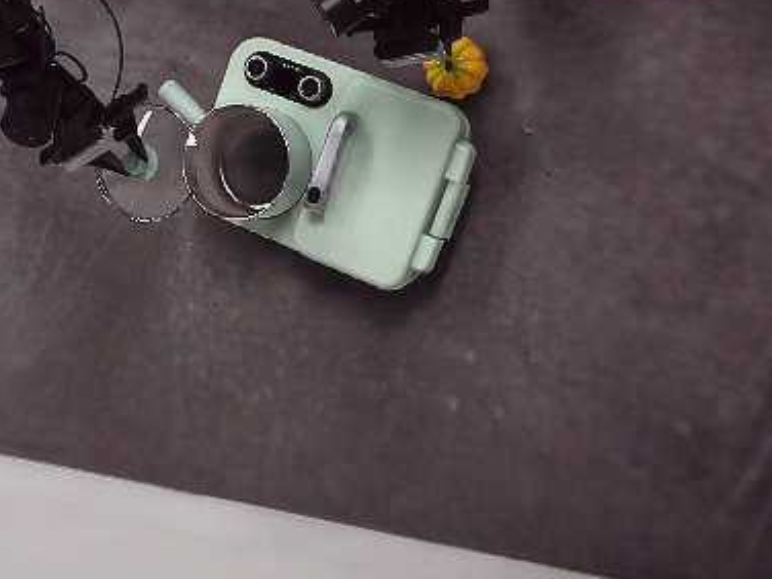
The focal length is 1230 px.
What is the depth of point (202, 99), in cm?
181.2
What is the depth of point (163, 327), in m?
1.846
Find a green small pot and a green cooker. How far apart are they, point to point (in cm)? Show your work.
Green small pot: pixel (276, 169), depth ~ 171.1 cm
Green cooker: pixel (399, 208), depth ~ 160.3 cm
Difference across the image ~ 16.6 cm
Depth difference = 171.1 - 160.3 = 10.8 cm
Straight-line distance = sqrt(difference across the image**2 + depth difference**2) = sqrt(16.6**2 + 10.8**2) = 19.8 cm
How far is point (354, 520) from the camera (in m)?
1.731
